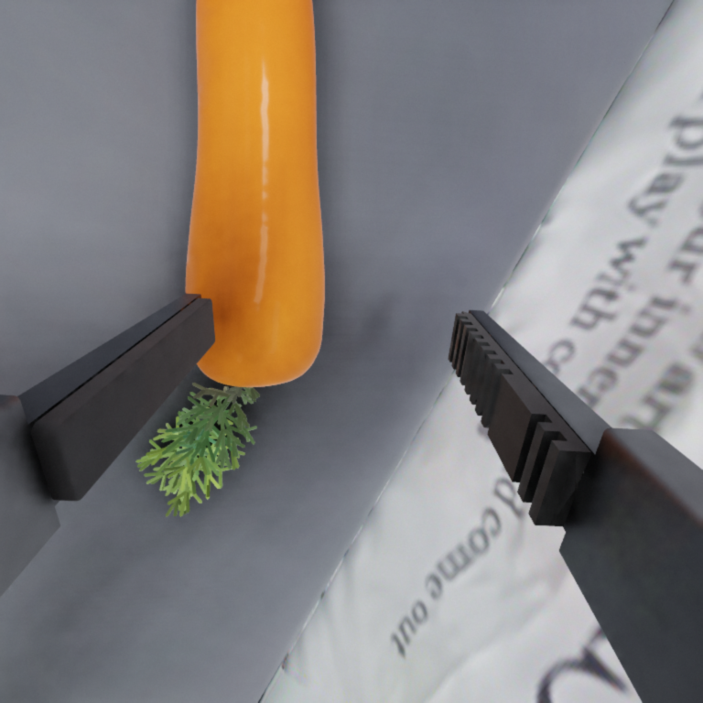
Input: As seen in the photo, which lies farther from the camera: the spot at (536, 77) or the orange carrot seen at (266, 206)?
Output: The spot at (536, 77) sits farther back.
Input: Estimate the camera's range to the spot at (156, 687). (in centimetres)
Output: Around 21.1 centimetres.
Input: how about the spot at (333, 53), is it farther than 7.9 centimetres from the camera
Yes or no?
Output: yes
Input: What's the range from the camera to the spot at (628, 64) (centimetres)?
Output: Maybe 15.1 centimetres.
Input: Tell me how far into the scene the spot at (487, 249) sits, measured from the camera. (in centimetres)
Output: Looks like 16.5 centimetres.
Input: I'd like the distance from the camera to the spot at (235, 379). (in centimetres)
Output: Estimated at 11.5 centimetres.
